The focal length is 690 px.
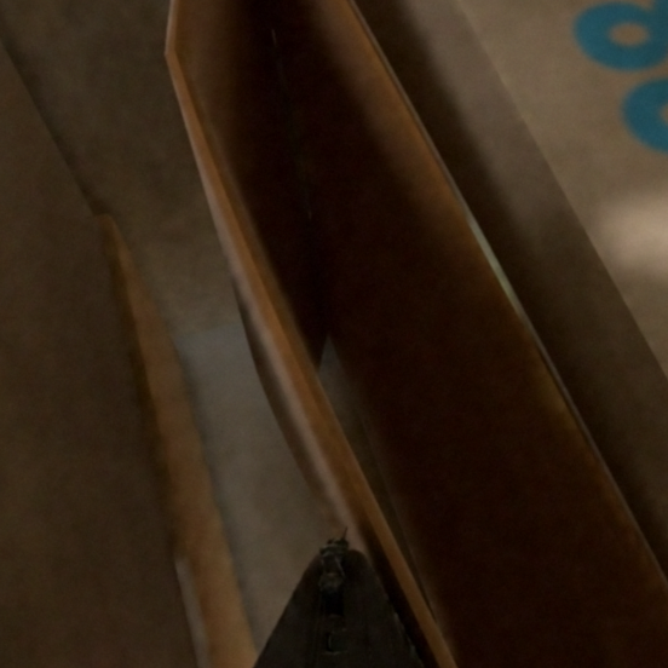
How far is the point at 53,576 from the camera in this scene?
127mm

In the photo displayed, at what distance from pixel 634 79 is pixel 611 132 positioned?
16mm

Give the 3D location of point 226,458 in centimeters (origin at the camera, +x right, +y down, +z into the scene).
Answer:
(-6.2, 7.4, 41.4)

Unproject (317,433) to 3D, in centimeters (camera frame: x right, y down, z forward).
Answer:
(-0.2, 1.5, 10.1)

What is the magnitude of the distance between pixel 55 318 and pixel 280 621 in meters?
0.134

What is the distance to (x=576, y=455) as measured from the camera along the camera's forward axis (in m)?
0.126

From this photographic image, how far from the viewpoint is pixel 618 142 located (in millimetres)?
136

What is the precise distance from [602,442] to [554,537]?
0.093 feet

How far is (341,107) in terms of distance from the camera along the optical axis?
7.98 inches

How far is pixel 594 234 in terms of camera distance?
127 mm

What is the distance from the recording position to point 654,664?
126 millimetres

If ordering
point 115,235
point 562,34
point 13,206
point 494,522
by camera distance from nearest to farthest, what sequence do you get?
point 562,34 → point 13,206 → point 494,522 → point 115,235

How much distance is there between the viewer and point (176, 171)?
318 mm

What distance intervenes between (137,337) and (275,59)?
4.89 inches

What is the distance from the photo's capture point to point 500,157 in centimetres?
15.3

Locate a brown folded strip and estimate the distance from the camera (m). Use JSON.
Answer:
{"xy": [520, 618], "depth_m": 0.210}

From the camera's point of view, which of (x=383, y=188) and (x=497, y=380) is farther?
(x=383, y=188)

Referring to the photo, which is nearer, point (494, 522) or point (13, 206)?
point (13, 206)
